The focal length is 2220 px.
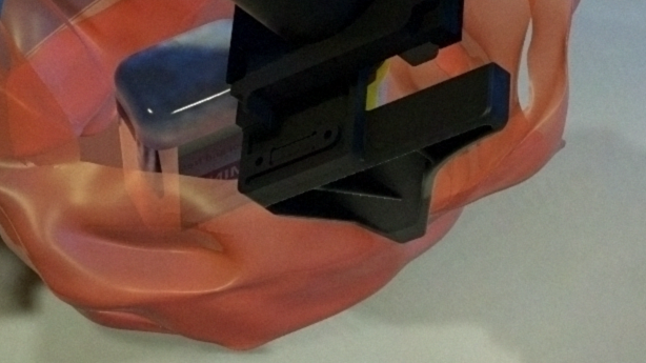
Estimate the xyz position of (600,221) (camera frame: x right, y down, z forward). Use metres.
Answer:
(0.123, 0.018, 0.984)

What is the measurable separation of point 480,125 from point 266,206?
0.091 metres

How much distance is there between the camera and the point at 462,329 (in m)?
0.954

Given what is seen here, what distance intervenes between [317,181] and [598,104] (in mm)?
319

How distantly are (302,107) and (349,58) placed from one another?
3.7cm

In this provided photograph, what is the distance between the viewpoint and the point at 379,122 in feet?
2.351

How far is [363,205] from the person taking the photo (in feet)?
2.540

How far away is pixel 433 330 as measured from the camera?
95.3cm

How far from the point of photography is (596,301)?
963 mm

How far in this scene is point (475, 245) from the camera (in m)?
0.975

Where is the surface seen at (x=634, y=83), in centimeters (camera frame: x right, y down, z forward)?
(14.4, -4.5, 102.2)

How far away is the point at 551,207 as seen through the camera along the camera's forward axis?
3.237 feet

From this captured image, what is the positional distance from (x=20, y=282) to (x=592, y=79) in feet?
0.911

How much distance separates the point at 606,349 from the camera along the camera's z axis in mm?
950

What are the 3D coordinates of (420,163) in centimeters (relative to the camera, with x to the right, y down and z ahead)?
(3.3, -0.6, 74.6)

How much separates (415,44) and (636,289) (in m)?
0.302

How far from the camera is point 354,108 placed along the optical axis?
0.718 meters
